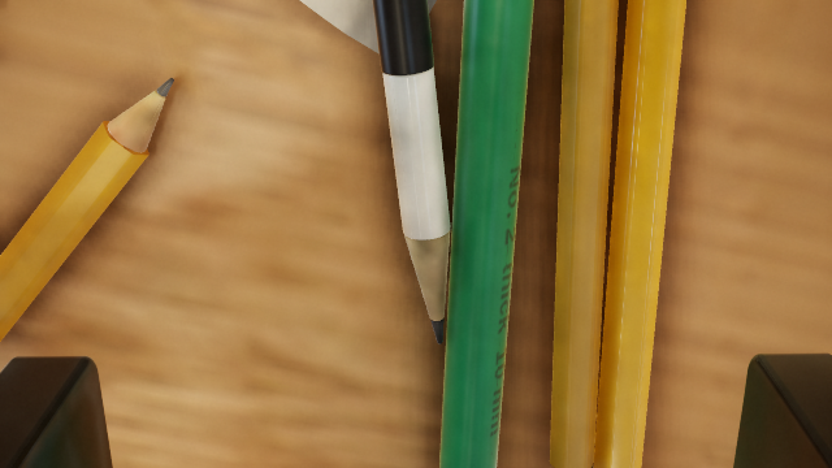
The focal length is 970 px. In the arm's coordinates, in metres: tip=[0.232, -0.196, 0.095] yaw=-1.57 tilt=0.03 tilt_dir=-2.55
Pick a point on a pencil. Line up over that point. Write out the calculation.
Pencil: at (415, 138)
Going straight down, the gripper lands at: (415, 237)
Gap right in the image ≈ 0.000 m
Gap up in the image ≈ 0.015 m
Image right, in the arm's axes = (cos(yaw), sin(yaw)) = (cos(-1.57), sin(-1.57)) = (0.001, -1.000)
Image up, in the arm's axes = (-sin(yaw), cos(yaw)) = (1.000, 0.001)
Move = gap right × image right + gap up × image up = 0.000 × (0.001, -1.000) + 0.015 × (1.000, 0.001) = (0.015, 0.000) m
Target = tip + move = (0.232, -0.196) + (0.015, 0.000) = (0.247, -0.196) m
Distance to move = √(0.015² + 0.000²) = 0.015 m
Lined up already (within 0.02 m)? 0.015 < 0.02, so yes
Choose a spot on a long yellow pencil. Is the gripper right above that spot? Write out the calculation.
Long yellow pencil: at (644, 43)
Going straight down, the gripper lands at: (415, 237)
Gap right in the image ≈ 0.032 m
Gap up in the image ≈ 0.028 m
Image right, in the arm's axes = (cos(yaw), sin(yaw)) = (cos(-1.57), sin(-1.57)) = (0.001, -1.000)
Image up, in the arm's axes = (-sin(yaw), cos(yaw)) = (1.000, 0.001)
Move = gap right × image right + gap up × image up = 0.032 × (0.001, -1.000) + 0.028 × (1.000, 0.001) = (0.028, -0.032) m
Target = tip + move = (0.232, -0.196) + (0.028, -0.032) = (0.260, -0.228) m
Distance to move = √(0.028² + (-0.032)²) = 0.043 m
Lined up (within 0.02 m)? 0.043 ≥ 0.02, so no
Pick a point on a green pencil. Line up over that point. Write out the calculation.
Green pencil: at (484, 258)
Going straight down, the gripper lands at: (415, 237)
Gap right in the image ≈ 0.010 m
Gap up in the image ≈ -0.004 m
Image right, in the arm's axes = (cos(yaw), sin(yaw)) = (cos(-1.57), sin(-1.57)) = (0.001, -1.000)
Image up, in the arm's axes = (-sin(yaw), cos(yaw)) = (1.000, 0.001)
Move = gap right × image right + gap up × image up = 0.010 × (0.001, -1.000) + (-0.004) × (1.000, 0.001) = (-0.004, -0.010) m
Target = tip + move = (0.232, -0.196) + (-0.004, -0.010) = (0.228, -0.206) m
Distance to move = √((-0.004)² + (-0.010)²) = 0.011 m
Lined up already (within 0.02 m)? 0.011 < 0.02, so yes
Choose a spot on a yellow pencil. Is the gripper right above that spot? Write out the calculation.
Yellow pencil: at (122, 147)
Going straight down, the gripper lands at: (415, 237)
Gap right in the image ≈ -0.043 m
Gap up in the image ≈ 0.013 m
Image right, in the arm's axes = (cos(yaw), sin(yaw)) = (cos(-1.57), sin(-1.57)) = (0.001, -1.000)
Image up, in the arm's axes = (-sin(yaw), cos(yaw)) = (1.000, 0.001)
Move = gap right × image right + gap up × image up = -0.043 × (0.001, -1.000) + 0.013 × (1.000, 0.001) = (0.013, 0.043) m
Target = tip + move = (0.232, -0.196) + (0.013, 0.043) = (0.245, -0.153) m
Distance to move = √(0.013² + 0.043²) = 0.045 m
Lined up (within 0.02 m)? 0.045 ≥ 0.02, so no
